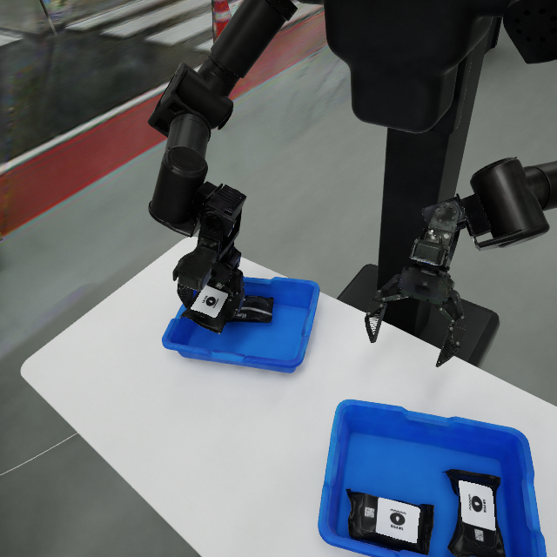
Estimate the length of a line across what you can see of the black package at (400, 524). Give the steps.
Real size ≈ 13.2 cm
Opposite edges: (349, 514), (432, 531)
Apparent size = √((432 - 349)² + (531 - 514)²) = 85 px
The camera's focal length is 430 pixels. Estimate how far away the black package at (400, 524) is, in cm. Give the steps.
Depth = focal length · real size / apparent size = 430 · 13.2 / 85 = 66.8 cm
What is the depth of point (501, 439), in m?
0.733
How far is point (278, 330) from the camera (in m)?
1.021
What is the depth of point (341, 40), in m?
0.754
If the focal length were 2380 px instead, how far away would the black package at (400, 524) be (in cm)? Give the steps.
Depth = focal length · real size / apparent size = 2380 · 13.2 / 85 = 369.6 cm
